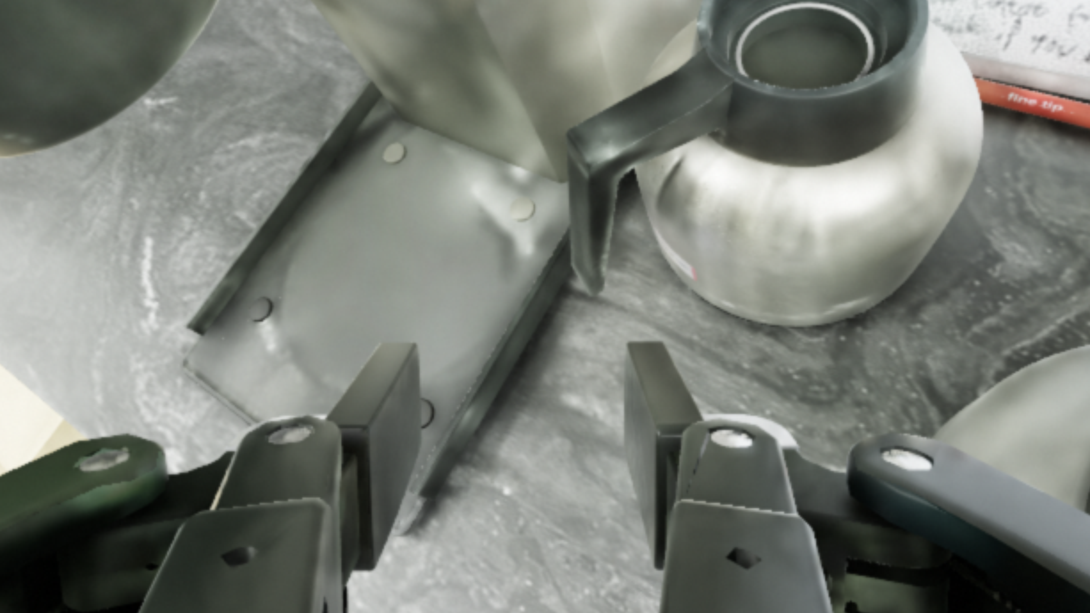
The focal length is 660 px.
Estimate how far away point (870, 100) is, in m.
0.253
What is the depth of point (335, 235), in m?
0.475
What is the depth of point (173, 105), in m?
0.605
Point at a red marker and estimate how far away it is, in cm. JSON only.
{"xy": [1046, 107], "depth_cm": 38.5}
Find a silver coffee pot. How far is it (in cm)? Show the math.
Position in the image: (790, 63)
Edge pixels: (581, 122), (983, 122)
Span in the image = 983 − 581 = 402 px
True span ≈ 17.6 cm
Distance = focal length × true span ÷ span in the image = 660 × 17.6 ÷ 402 = 28.9 cm
